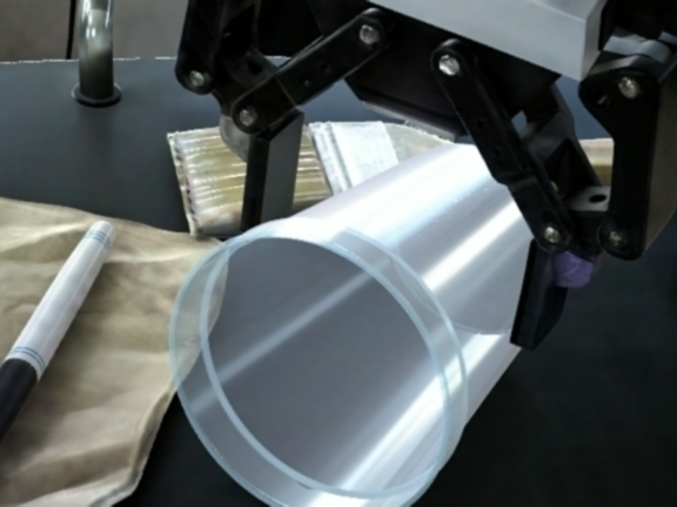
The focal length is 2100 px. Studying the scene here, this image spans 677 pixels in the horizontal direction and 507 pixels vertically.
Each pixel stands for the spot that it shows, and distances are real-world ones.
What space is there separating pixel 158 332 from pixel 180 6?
4.910 feet

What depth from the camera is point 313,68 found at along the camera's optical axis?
23.39 inches

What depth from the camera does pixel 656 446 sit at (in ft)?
2.164

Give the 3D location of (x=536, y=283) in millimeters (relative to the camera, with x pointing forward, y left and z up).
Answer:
(601, -57, -9)

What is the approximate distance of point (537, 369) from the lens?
27.00 inches

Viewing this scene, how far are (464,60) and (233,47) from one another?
0.092 meters

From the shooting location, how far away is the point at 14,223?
2.356 ft

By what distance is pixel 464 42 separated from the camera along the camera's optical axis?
0.571m

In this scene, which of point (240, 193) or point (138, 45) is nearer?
point (240, 193)

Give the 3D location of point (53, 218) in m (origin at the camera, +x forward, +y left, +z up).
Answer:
(0.722, 0.098, 0.012)

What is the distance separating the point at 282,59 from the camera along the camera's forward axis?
831 mm

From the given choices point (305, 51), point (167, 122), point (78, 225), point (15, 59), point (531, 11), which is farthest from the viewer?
point (15, 59)

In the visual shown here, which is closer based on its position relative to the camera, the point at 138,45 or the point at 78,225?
the point at 78,225

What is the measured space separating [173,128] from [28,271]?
11.1cm

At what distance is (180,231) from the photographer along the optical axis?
2.390 ft

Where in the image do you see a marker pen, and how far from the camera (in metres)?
[75,289], 0.672 metres

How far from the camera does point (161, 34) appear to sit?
2156 millimetres

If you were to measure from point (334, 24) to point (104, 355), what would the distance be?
0.141 metres
